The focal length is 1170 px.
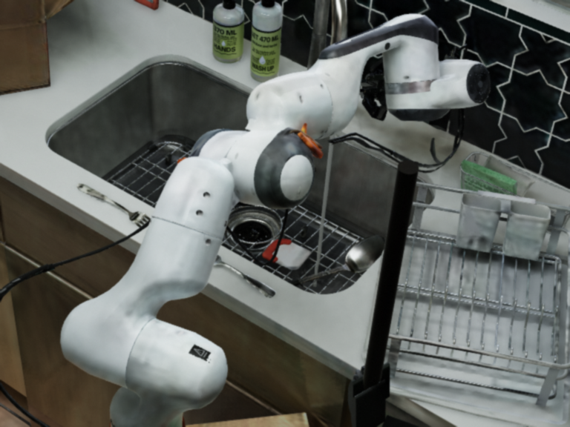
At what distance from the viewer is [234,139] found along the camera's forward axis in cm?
177.6

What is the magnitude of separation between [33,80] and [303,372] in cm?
86.7

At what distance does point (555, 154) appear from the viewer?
2285mm

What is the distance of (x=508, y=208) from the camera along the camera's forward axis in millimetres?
2064

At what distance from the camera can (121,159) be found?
2.61 m

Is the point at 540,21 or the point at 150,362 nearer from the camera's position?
the point at 150,362

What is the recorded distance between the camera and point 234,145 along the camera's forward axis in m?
1.76

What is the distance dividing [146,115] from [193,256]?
3.297ft

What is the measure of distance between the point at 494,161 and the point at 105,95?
0.83 metres

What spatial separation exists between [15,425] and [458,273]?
4.398 ft

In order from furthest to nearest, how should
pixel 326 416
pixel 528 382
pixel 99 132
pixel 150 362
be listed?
pixel 99 132, pixel 326 416, pixel 528 382, pixel 150 362

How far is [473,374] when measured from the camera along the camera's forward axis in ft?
6.40

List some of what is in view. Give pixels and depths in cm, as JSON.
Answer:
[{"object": "large spoon", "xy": [367, 245], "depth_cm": 242.8}, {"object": "metal dish rack", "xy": [554, 236], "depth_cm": 211.3}, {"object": "tall bottle", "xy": [269, 19], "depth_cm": 240.2}, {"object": "sink bottom grid", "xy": [168, 162], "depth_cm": 266.3}, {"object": "short bottle", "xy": [224, 20], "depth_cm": 248.0}, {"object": "green sponge", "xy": [496, 177], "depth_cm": 220.8}]

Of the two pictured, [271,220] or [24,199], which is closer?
[24,199]

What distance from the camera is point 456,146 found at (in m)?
2.18

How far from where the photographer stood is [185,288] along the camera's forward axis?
1.69 meters

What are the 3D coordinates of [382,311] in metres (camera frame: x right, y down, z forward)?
(0.118, 0.119, 1.417)

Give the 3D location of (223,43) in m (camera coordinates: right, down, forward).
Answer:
(-0.133, -0.366, 2.520)
